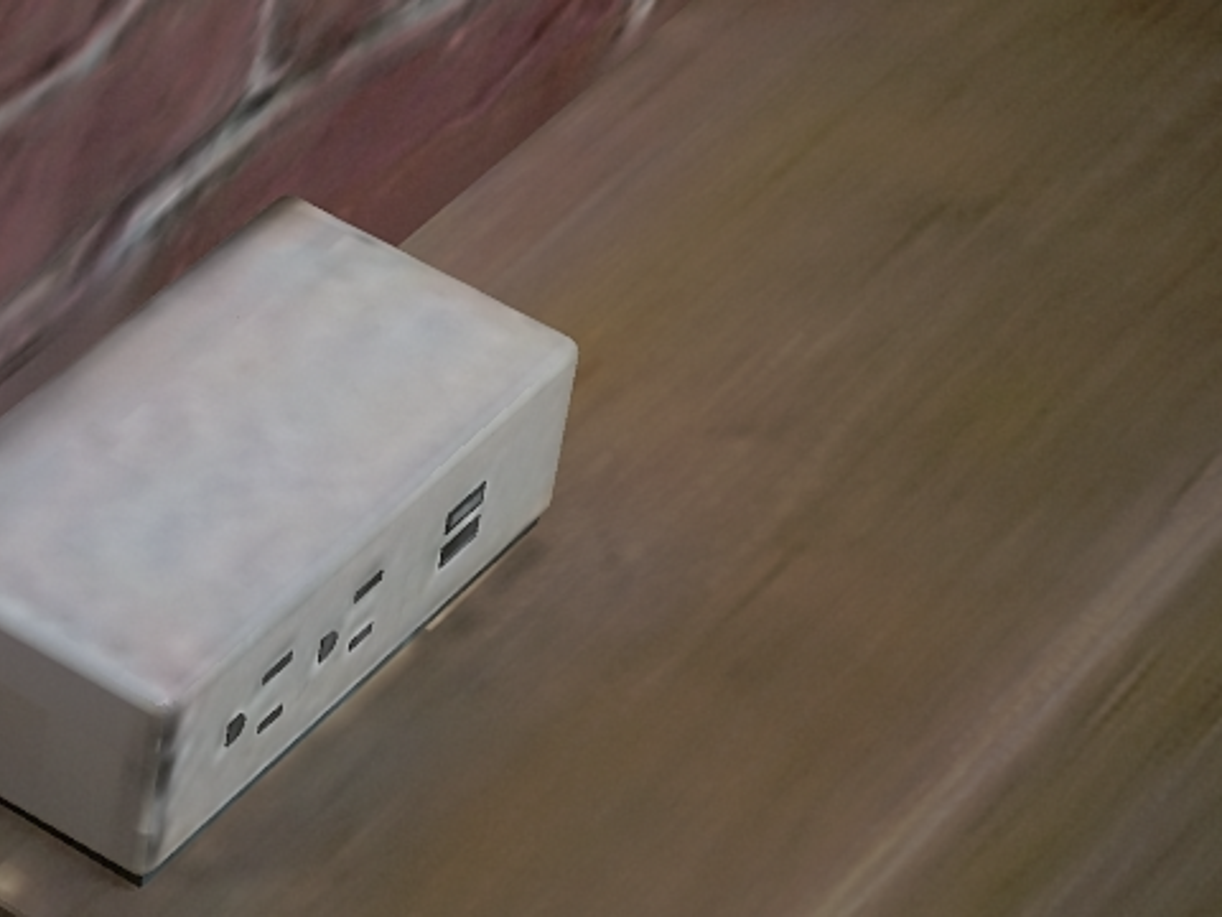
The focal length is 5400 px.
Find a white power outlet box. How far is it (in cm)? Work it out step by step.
Location: (184, 599)
Endpoints: (65, 366), (360, 687)
Size in the image = √((360 - 65)² + (687 - 366)²) = 436 px
Physical size ≈ 8.2 cm
Distance = focal length · physical size / size in the image = 5400 · 8.2 / 436 = 101.6 cm
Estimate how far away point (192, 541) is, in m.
0.98
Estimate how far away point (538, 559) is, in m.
1.06
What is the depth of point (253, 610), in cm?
97.2
